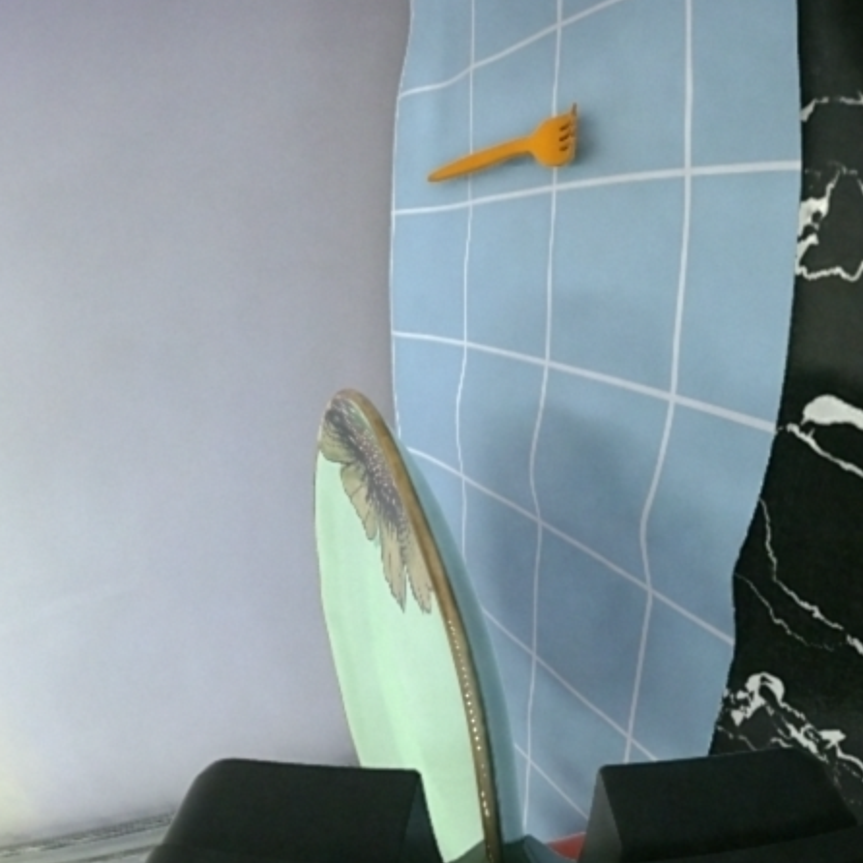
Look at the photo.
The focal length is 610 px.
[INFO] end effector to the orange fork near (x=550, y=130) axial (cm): 17.1
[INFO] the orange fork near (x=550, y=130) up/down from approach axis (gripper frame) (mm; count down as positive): -209
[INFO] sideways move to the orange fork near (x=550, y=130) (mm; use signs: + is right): 23
